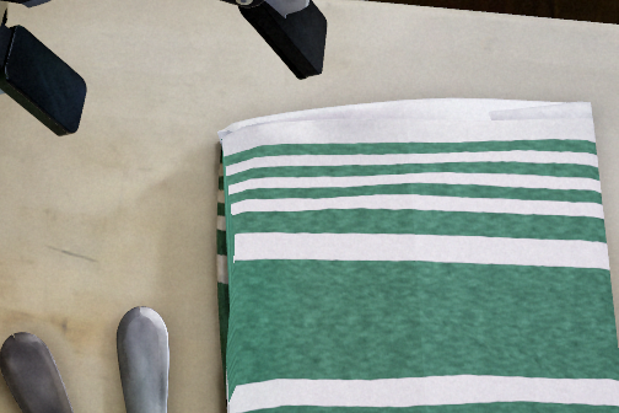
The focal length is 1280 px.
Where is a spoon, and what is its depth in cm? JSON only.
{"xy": [20, 354], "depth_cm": 53.6}
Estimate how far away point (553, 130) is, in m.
0.550
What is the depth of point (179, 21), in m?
0.584
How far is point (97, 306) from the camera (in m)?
0.548
